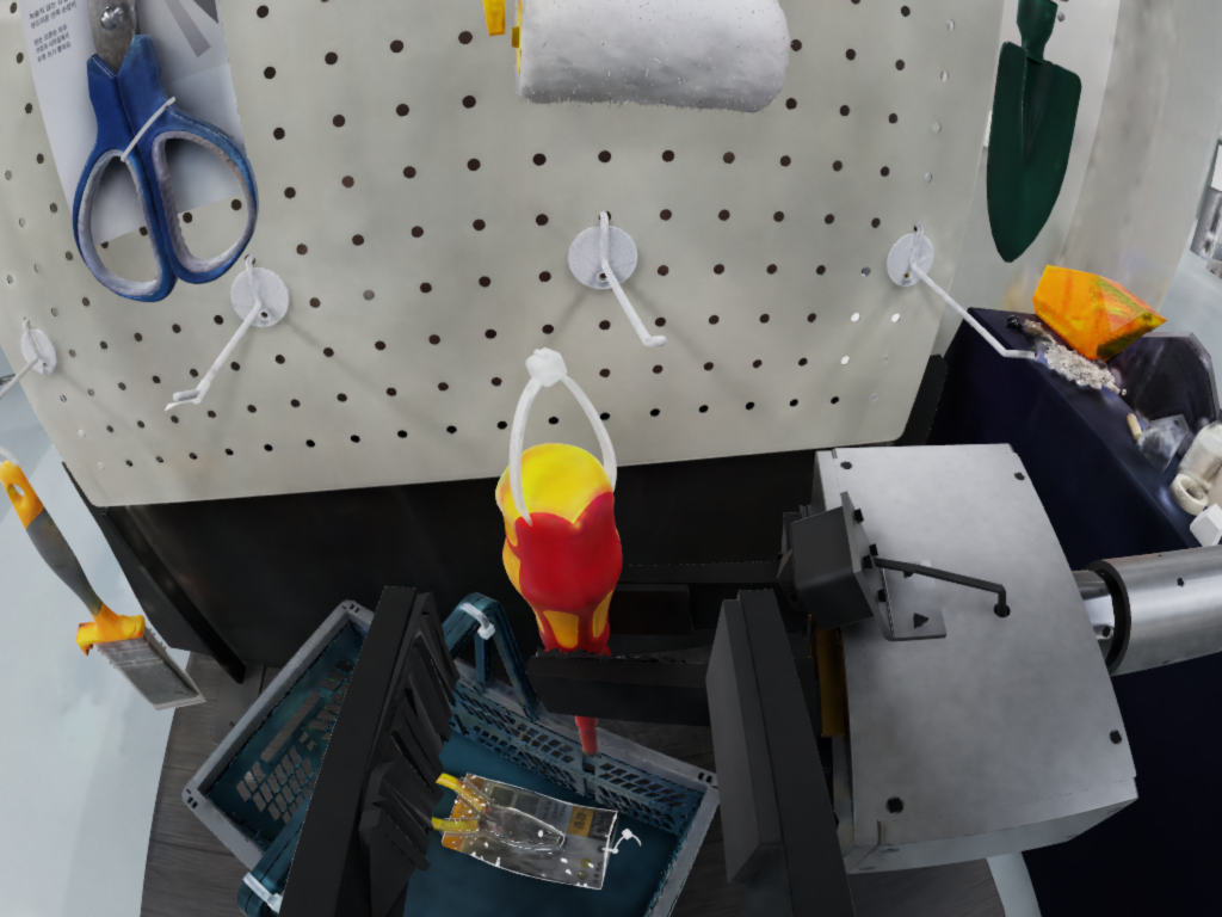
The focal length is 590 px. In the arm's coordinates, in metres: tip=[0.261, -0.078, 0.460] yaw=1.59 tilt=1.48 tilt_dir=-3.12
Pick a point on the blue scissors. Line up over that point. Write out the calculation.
Blue scissors: pixel (124, 164)
Spot straight below the gripper: (598, 885)
Gap right in the picture ≈ -0.158 m
Gap up in the picture ≈ 0.104 m
Picture right, in the arm's axes = (cos(yaw), sin(yaw)) = (cos(1.59), sin(1.59)) = (-0.019, 1.000)
Picture up, in the arm's axes = (-sin(yaw), cos(yaw)) = (-1.000, -0.019)
Move = gap right × picture right + gap up × picture up = -0.158 × (-0.019, 1.000) + 0.104 × (-1.000, -0.019) = (-0.101, -0.160) m
Target = tip + move = (0.261, -0.078) + (-0.101, -0.160) = (0.160, -0.238) m
Distance to move = √((-0.101)² + (-0.160)²) = 0.189 m
Lined up before the move (within 0.02 m)? 0.189 ≥ 0.02, so no
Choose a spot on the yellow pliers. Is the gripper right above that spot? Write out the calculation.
Yellow pliers: pixel (492, 817)
Spot straight below the gripper: (598, 885)
Gap right in the picture ≈ -0.085 m
Gap up in the picture ≈ 0.052 m
Picture right, in the arm's axes = (cos(yaw), sin(yaw)) = (cos(1.59), sin(1.59)) = (-0.019, 1.000)
Picture up, in the arm's axes = (-sin(yaw), cos(yaw)) = (-1.000, -0.019)
Move = gap right × picture right + gap up × picture up = -0.085 × (-0.019, 1.000) + 0.052 × (-1.000, -0.019) = (-0.050, -0.086) m
Target = tip + move = (0.261, -0.078) + (-0.050, -0.086) = (0.211, -0.164) m
Distance to move = √((-0.050)² + (-0.086)²) = 0.099 m
Lined up (within 0.02 m)? 0.099 ≥ 0.02, so no
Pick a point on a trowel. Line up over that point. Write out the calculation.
Trowel: pixel (1022, 111)
Spot straight below the gripper: (598, 885)
Gap right in the picture ≈ 0.176 m
Gap up in the picture ≈ 0.166 m
Picture right, in the arm's axes = (cos(yaw), sin(yaw)) = (cos(1.59), sin(1.59)) = (-0.019, 1.000)
Picture up, in the arm's axes = (-sin(yaw), cos(yaw)) = (-1.000, -0.019)
Move = gap right × picture right + gap up × picture up = 0.176 × (-0.019, 1.000) + 0.166 × (-1.000, -0.019) = (-0.169, 0.173) m
Target = tip + move = (0.261, -0.078) + (-0.169, 0.173) = (0.092, 0.095) m
Distance to move = √((-0.169)² + 0.173²) = 0.242 m
Lined up before the move (within 0.02 m)? 0.242 ≥ 0.02, so no
